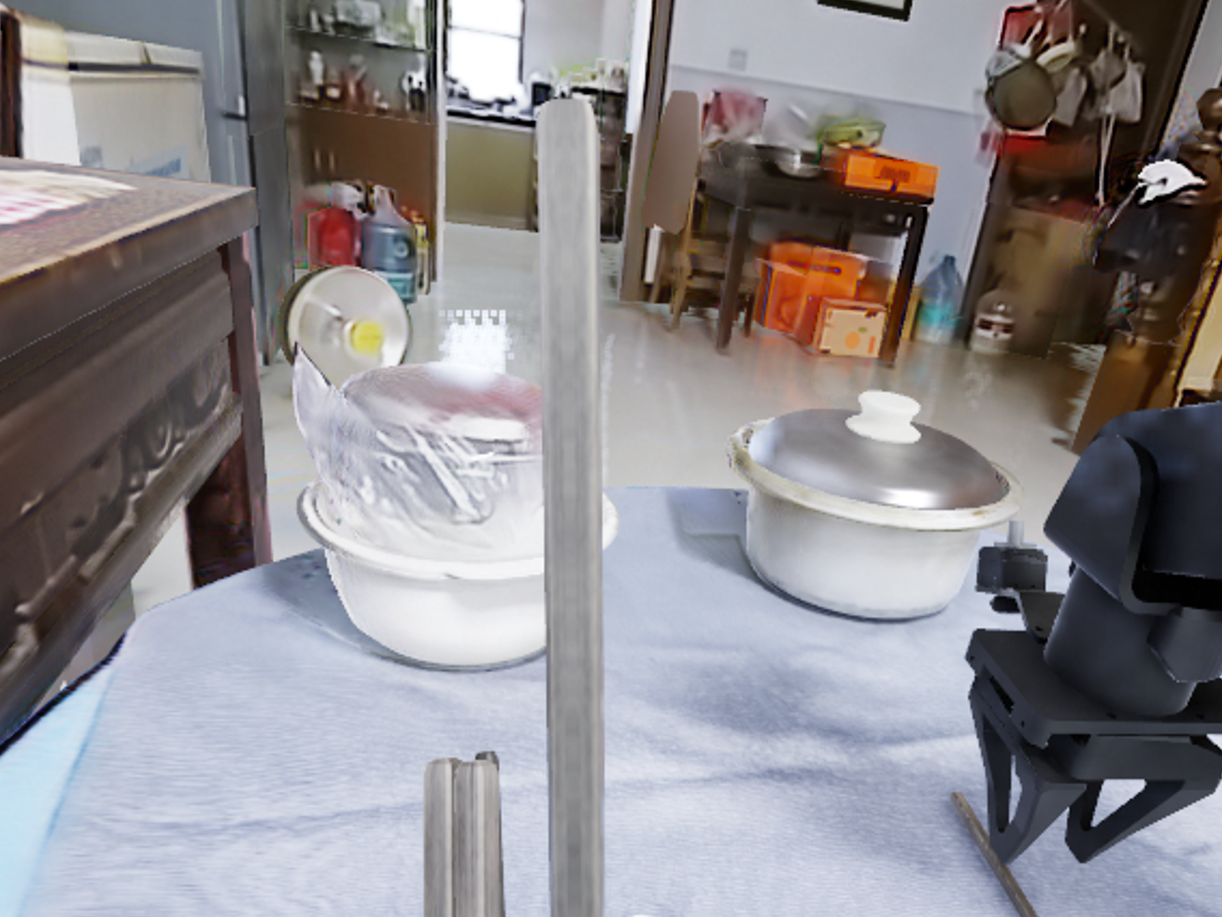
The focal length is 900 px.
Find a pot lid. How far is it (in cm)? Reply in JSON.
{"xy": [964, 478], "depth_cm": 64.1}
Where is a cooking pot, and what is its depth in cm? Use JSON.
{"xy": [861, 552], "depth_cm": 64.4}
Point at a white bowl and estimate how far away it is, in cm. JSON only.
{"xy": [411, 597], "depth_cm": 50.4}
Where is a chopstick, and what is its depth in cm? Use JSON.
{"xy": [960, 806], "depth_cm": 48.7}
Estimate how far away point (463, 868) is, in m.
0.153
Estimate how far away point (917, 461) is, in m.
0.647
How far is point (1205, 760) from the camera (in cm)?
36.0
